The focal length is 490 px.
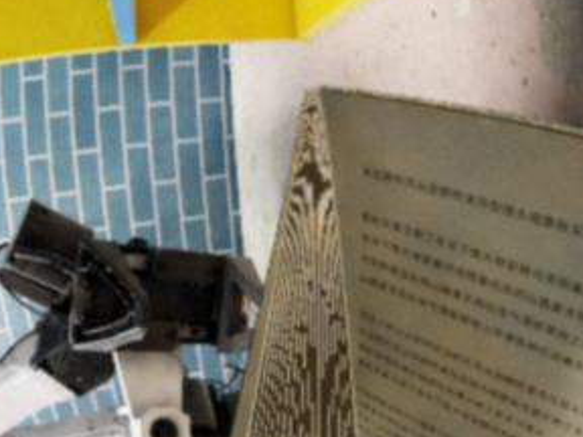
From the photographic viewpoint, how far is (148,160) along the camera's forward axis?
0.749m

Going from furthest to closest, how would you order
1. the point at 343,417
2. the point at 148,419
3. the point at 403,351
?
1. the point at 148,419
2. the point at 403,351
3. the point at 343,417

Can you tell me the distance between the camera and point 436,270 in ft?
0.454

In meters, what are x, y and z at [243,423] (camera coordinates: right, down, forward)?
(-0.003, 0.014, 0.032)

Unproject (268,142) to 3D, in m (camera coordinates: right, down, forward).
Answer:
(-0.026, -0.082, 0.523)

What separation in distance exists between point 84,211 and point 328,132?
673 millimetres

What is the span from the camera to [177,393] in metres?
0.314

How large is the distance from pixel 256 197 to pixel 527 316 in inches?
20.10

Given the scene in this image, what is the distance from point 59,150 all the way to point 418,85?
0.644 meters

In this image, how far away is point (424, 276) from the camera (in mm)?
142

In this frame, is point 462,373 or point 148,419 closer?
point 462,373

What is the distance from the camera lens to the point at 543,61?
14.4cm

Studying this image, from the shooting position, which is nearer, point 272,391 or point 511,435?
point 272,391

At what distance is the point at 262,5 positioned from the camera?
1.125 ft

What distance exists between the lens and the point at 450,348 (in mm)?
144

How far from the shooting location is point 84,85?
2.298 ft

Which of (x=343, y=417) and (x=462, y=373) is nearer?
(x=343, y=417)

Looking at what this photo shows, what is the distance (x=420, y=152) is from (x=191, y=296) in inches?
9.01

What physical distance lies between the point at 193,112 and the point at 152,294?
0.509 meters

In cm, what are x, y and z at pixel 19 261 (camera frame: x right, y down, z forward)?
(-20.3, 3.1, 32.2)

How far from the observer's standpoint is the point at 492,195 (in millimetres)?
118

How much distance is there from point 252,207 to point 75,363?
33.6 cm

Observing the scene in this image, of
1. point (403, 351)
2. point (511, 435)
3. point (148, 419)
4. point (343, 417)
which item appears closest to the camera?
point (343, 417)
